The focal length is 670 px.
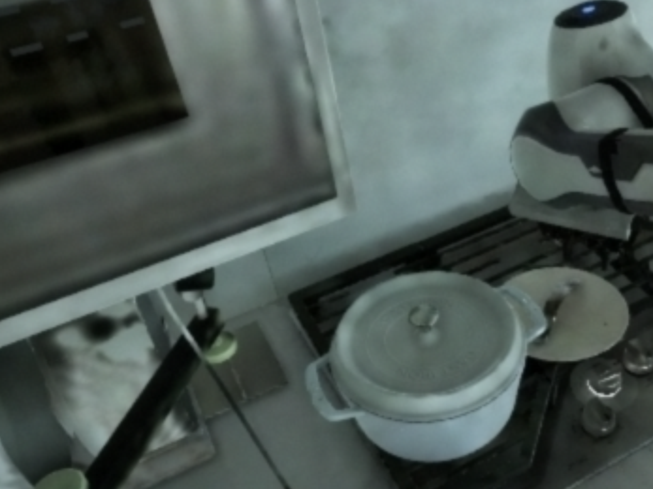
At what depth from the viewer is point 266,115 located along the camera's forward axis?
386mm

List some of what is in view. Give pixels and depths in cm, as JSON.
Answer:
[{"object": "light blue dutch oven", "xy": [460, 441], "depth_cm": 75.3}, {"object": "dutch oven lid", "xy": [384, 350], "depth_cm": 80.2}]

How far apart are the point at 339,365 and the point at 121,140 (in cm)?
48.1

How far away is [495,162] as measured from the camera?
121.2 centimetres

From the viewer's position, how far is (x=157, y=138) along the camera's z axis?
1.218 feet

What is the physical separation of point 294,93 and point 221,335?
0.409m

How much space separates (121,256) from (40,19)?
0.131m

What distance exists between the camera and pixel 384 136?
109.9cm

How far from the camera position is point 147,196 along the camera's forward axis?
38.6 centimetres

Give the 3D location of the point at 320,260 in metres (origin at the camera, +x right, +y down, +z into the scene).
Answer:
(-0.004, 0.029, 1.177)

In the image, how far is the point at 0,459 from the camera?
29.51 inches

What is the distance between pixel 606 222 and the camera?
66.2 centimetres

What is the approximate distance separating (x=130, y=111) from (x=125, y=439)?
335 mm

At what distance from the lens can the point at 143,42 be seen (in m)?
0.343

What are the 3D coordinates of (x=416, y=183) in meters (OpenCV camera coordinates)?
(0.163, -0.106, 1.170)
